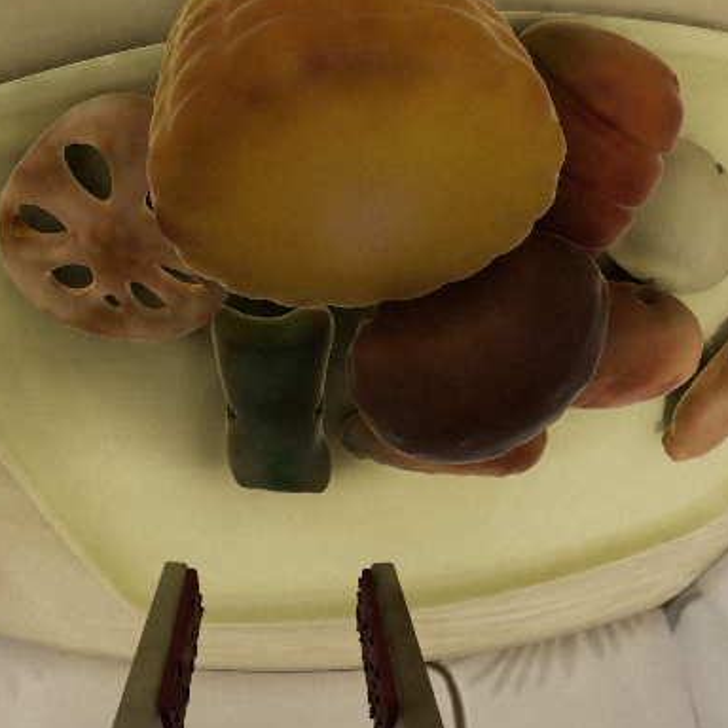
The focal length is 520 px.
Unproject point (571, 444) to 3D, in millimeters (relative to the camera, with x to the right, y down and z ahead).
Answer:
(69, 28, 162)

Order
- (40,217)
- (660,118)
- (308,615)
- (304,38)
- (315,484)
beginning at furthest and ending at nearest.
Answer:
(308,615), (315,484), (40,217), (660,118), (304,38)

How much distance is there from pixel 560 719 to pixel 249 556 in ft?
0.896

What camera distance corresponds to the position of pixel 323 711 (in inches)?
11.25

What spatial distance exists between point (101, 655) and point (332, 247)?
35.1cm

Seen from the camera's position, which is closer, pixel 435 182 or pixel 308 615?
pixel 435 182

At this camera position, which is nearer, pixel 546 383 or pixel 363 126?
pixel 363 126

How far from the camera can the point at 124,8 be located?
6.7 cm

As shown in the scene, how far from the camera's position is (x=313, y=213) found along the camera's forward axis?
53mm

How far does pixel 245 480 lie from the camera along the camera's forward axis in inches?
4.99

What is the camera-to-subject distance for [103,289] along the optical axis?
90 millimetres

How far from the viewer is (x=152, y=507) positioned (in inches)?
6.14

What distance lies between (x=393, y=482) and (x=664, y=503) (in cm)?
14.6

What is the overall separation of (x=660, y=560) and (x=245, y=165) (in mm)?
337

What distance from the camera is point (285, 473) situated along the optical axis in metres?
0.124

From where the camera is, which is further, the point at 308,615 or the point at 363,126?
the point at 308,615

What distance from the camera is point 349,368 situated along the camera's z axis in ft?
0.306

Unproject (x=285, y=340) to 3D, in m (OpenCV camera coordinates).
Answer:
(-0.015, -0.005, 0.099)

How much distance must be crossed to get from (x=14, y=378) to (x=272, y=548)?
108 millimetres

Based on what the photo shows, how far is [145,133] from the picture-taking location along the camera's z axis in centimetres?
6.7

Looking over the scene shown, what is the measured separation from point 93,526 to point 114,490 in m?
0.024

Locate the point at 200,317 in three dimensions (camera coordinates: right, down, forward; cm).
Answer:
(-3.3, -0.9, 9.9)

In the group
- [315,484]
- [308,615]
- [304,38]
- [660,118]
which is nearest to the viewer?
[304,38]
